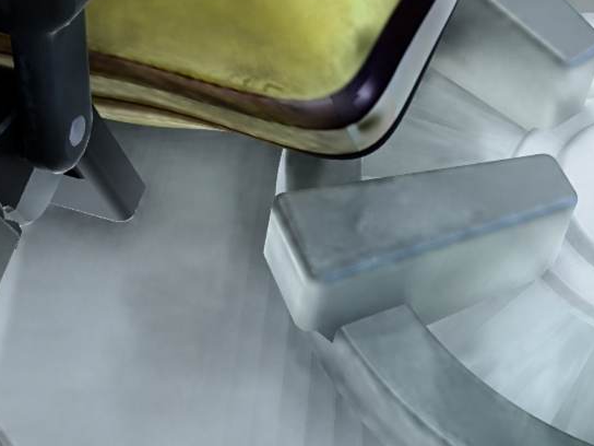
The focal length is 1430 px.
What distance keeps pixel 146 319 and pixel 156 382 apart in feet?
0.038

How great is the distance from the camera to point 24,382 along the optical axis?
0.727 ft

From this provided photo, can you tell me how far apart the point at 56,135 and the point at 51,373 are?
0.053 meters

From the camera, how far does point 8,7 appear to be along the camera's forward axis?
17.1 cm

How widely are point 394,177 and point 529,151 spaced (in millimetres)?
40

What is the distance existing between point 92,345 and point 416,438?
0.174ft

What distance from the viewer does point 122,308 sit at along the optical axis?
0.759 ft

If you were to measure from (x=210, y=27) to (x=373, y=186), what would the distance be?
3.5 cm

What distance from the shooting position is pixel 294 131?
215 mm

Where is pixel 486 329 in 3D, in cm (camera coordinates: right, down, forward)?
(3.0, 1.7, 23.1)

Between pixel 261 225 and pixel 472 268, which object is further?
pixel 261 225

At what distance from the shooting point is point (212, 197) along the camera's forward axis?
247mm

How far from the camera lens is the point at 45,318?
9.01 inches

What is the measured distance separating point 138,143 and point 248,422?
0.058m

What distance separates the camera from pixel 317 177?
236 mm

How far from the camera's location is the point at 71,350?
0.741 feet

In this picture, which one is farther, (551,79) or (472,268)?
(551,79)

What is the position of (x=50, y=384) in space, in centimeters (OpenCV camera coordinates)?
(-3.8, 2.5, 22.2)

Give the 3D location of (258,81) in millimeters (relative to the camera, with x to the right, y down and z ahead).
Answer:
(-6, -20, 206)

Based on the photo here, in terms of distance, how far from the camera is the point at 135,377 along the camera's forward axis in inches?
8.82
